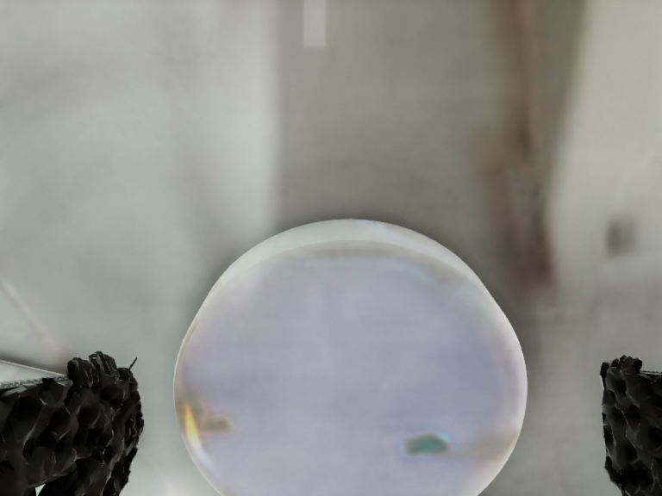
Prompt: From this vantage point, how far off is the white jar lid at (x=315, y=325) in cm?
Response: About 8.6 centimetres

Prompt: Checking: how far is the white jar lid at (x=315, y=325) from point (x=215, y=337) in cm?
Response: About 1.8 centimetres

Prompt: How far is point (x=499, y=316) from me, looking through this camera in cm?
Response: About 8.7 centimetres

Prompt: Is point (x=257, y=348) less than 4.1 centimetres away from where the picture was taken?
Response: No

Prompt: How far does the camera sit from point (x=273, y=437) in cm?
Response: About 9.5 centimetres

